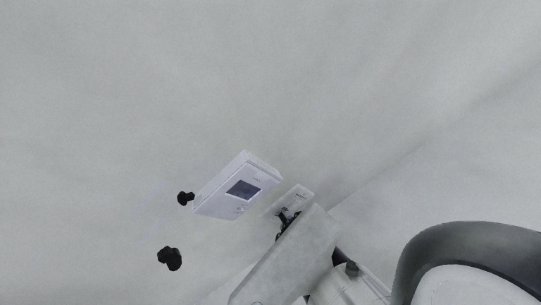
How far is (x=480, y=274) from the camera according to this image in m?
0.07

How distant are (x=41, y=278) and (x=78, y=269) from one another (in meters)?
0.04

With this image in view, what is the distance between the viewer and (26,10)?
9.1cm

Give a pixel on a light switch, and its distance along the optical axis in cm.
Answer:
[303, 195], 34.0 cm

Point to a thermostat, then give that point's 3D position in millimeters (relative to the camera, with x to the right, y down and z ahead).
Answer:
[231, 186], at (-53, 45, 210)

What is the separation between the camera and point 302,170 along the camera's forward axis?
0.946ft

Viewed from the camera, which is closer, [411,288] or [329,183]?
[411,288]

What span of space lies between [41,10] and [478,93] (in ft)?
2.06

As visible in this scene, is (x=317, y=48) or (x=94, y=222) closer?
(x=317, y=48)

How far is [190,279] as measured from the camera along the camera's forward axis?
17.03 inches

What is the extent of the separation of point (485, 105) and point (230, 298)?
0.63 metres

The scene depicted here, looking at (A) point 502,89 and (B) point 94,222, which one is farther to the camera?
(A) point 502,89

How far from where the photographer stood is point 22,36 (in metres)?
0.10

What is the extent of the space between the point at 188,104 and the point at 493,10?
40.6 centimetres

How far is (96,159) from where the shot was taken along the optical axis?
15.5cm

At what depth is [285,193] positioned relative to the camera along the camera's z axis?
0.32m

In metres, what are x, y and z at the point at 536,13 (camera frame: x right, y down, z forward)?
(0.405, -0.212, 0.238)

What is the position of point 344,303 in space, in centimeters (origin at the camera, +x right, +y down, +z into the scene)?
(6.4, 13.1, 13.6)

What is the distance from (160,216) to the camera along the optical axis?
237 millimetres
